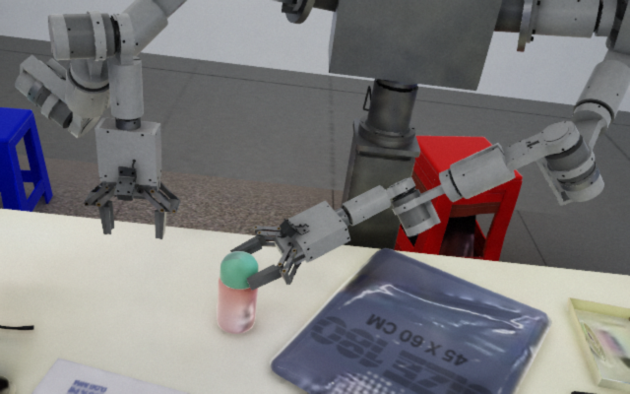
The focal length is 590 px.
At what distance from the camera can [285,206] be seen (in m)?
2.985

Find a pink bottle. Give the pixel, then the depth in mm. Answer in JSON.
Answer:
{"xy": [228, 310], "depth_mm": 1077}

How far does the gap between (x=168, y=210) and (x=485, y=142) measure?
5.859 feet

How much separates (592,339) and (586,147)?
1.464 feet

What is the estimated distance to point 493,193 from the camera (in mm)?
2242

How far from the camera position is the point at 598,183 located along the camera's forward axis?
103.9 centimetres

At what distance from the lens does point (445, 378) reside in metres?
1.039

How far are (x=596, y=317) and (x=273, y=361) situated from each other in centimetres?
72.8

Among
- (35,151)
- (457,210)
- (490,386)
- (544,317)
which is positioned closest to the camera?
(490,386)

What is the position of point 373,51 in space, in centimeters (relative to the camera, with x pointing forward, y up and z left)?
(121.3, 30.0, -12.1)

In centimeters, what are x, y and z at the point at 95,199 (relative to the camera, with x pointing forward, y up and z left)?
(95.5, -0.4, 35.6)

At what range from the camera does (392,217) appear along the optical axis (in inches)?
56.56

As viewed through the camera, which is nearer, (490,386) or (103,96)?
(103,96)

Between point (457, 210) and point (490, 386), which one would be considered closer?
point (490, 386)

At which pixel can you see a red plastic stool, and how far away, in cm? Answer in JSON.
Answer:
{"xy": [472, 210], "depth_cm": 225.6}

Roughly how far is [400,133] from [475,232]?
1407 mm

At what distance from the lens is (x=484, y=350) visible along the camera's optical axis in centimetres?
111.1

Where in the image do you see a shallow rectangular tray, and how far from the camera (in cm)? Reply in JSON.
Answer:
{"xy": [615, 330], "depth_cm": 125.2}

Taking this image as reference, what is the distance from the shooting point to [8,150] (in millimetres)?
2311

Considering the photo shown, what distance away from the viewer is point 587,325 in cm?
124.0
